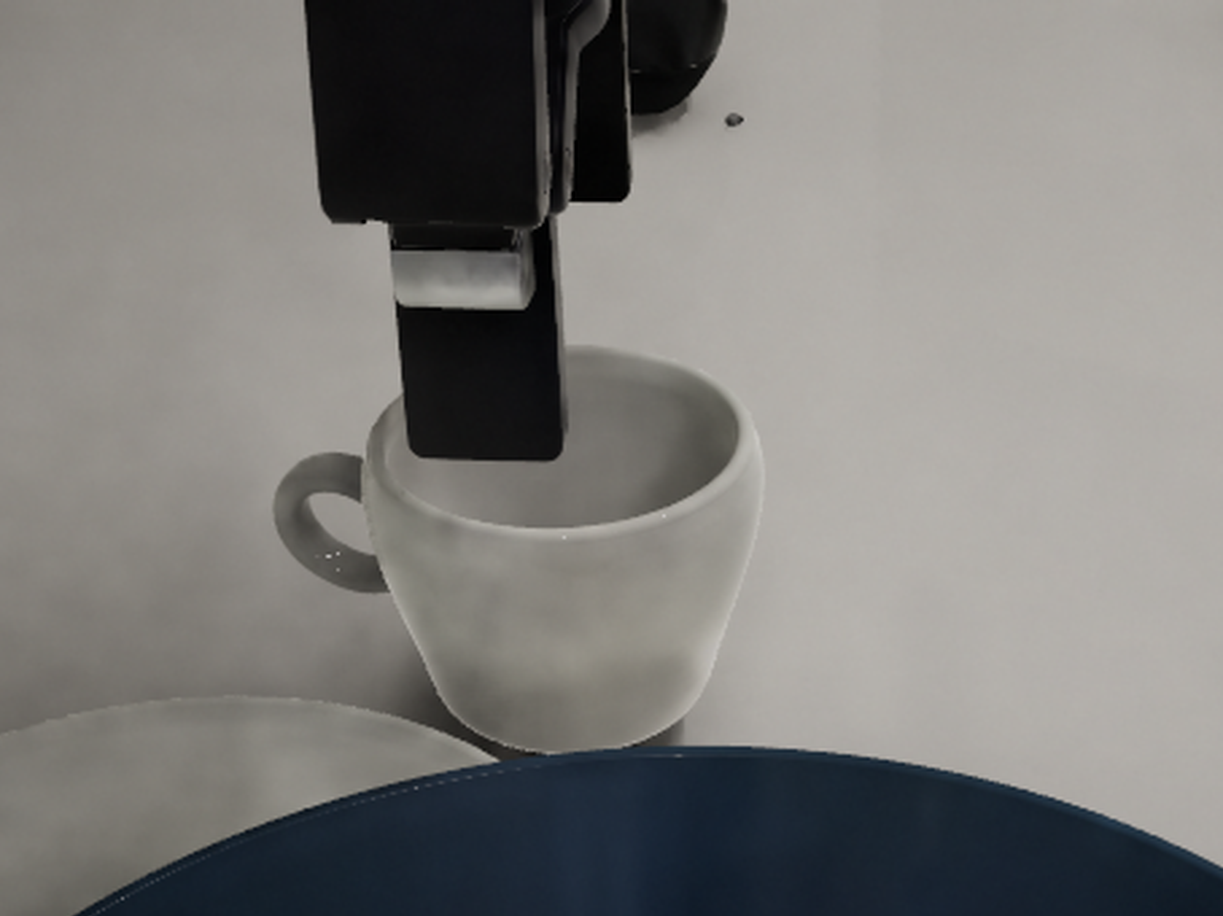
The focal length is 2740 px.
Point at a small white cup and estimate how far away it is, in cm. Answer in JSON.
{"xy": [580, 594], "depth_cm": 41.5}
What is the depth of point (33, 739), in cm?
42.5
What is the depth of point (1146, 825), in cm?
43.7
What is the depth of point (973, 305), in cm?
59.9
